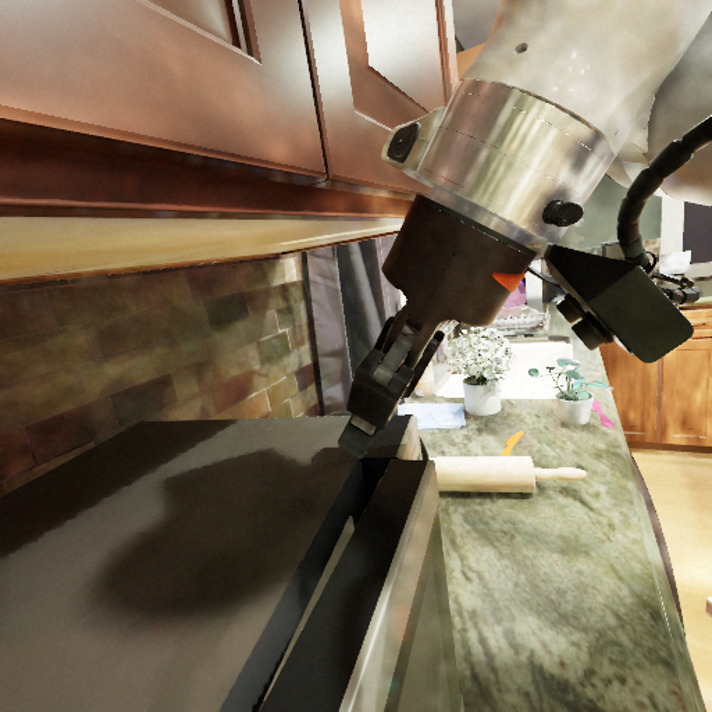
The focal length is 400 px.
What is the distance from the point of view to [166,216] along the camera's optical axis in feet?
0.65

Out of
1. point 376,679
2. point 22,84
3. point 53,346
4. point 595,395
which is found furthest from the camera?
point 595,395

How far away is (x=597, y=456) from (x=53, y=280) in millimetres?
965

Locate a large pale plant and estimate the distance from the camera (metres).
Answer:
(476, 394), 1.077 metres

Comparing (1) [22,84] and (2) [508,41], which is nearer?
(1) [22,84]

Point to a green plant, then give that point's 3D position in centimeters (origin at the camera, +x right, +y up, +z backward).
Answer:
(569, 399), at (51.8, -10.6, -97.4)

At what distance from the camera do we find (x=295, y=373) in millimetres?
896

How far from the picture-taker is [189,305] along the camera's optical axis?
0.65 metres

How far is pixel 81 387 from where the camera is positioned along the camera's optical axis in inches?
19.98

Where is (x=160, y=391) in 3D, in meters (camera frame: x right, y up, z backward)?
(-0.294, -0.053, -0.604)

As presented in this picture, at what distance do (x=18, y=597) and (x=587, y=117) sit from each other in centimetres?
38.0

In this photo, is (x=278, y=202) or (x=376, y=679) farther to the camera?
(x=278, y=202)

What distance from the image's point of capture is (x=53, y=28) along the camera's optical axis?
12.8cm

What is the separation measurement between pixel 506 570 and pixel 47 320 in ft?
2.26

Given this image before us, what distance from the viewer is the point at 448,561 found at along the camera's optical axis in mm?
611

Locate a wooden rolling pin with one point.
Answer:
(474, 477)

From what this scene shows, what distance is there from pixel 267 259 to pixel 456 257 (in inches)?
26.83

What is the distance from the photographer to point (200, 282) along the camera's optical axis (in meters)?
0.68

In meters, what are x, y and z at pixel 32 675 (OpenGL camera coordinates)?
(-0.144, -0.142, -0.179)

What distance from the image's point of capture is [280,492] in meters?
0.29
